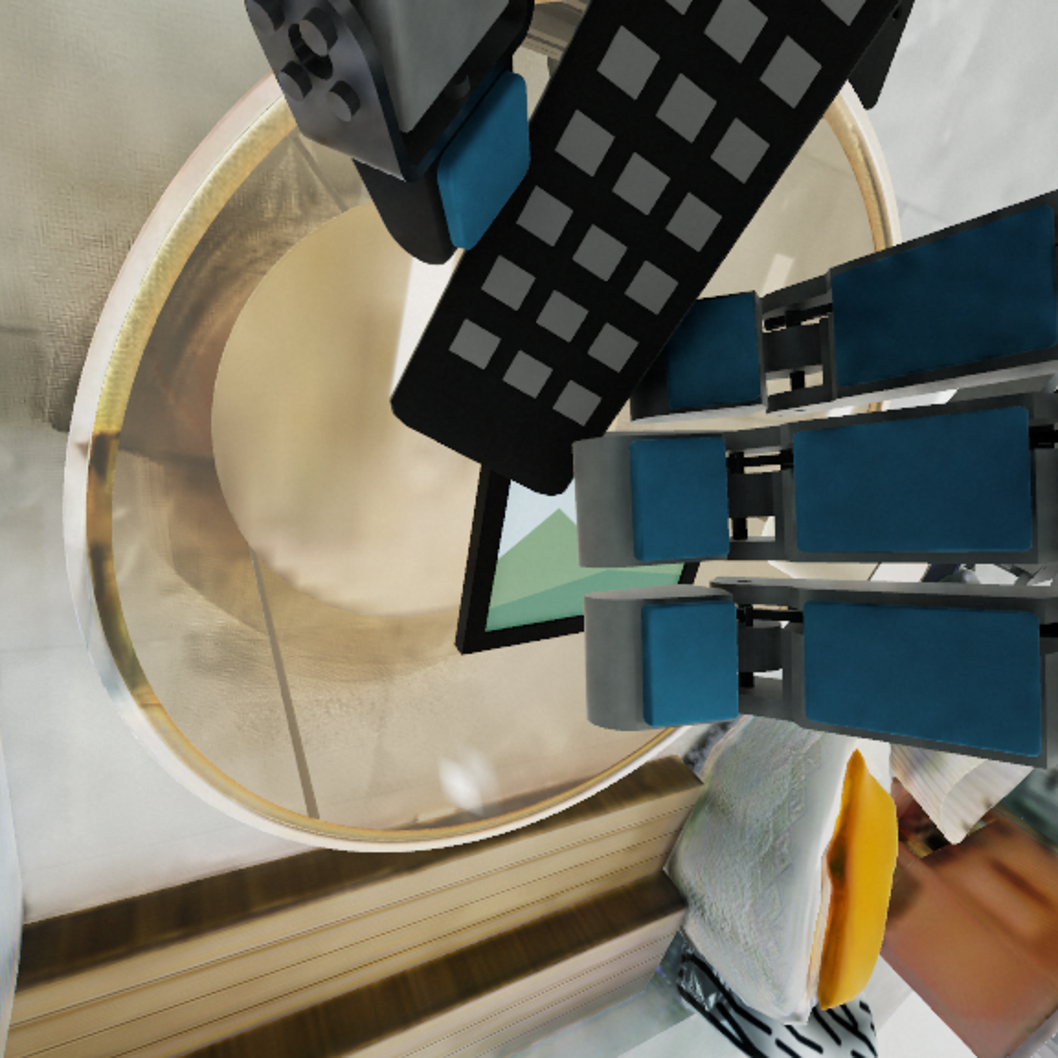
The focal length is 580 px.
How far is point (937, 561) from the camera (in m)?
0.096
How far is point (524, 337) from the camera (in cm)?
11.9
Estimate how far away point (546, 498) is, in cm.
36.9
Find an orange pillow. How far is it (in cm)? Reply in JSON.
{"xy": [853, 904], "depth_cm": 129.6}
